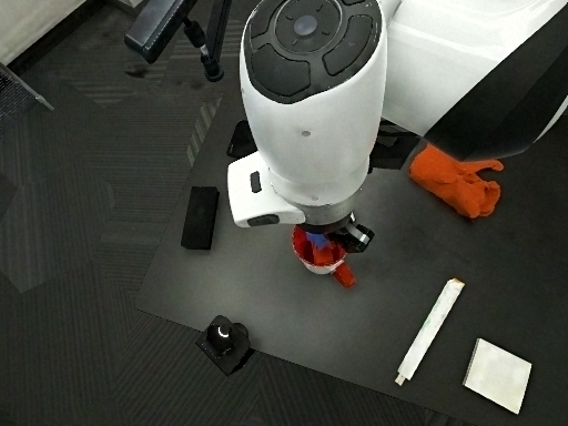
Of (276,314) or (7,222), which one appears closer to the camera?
(276,314)

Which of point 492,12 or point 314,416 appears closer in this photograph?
point 492,12

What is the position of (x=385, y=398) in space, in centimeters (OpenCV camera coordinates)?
(38.6, 70.7, 120.7)

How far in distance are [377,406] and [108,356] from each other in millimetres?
1147

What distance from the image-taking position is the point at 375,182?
637 mm

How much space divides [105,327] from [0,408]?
527 millimetres

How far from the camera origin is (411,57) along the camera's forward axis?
7.67 inches

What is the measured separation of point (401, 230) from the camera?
596mm

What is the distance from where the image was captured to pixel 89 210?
1.687 meters

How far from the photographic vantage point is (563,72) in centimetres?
16.7

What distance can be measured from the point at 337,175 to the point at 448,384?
470 mm

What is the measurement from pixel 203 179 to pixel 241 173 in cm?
40.9

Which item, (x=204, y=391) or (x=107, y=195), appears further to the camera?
(x=107, y=195)

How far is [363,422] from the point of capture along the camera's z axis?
1.188 meters

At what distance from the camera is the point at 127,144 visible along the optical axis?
1822 millimetres

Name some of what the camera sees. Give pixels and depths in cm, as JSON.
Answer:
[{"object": "orange cloth", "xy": [475, 191], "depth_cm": 57.6}, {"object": "black rectangular block", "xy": [208, 199], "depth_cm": 63.4}, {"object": "black table clamp", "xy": [223, 346], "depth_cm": 47.3}]

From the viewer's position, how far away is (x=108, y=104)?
6.423ft

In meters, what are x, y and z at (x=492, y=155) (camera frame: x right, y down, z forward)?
(0.137, -0.038, 0.208)
